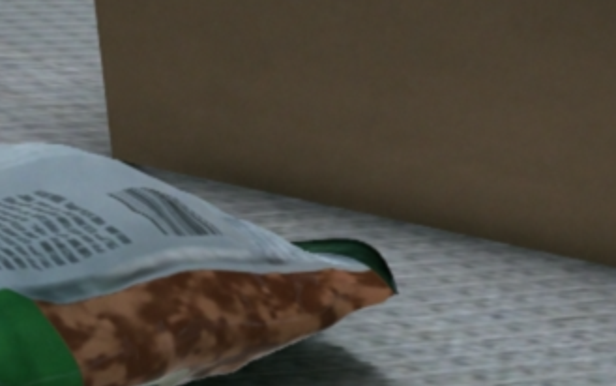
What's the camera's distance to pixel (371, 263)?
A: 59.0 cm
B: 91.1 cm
A
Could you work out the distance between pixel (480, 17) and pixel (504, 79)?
1.4 cm
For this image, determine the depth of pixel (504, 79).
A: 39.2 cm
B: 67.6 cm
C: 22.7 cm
B
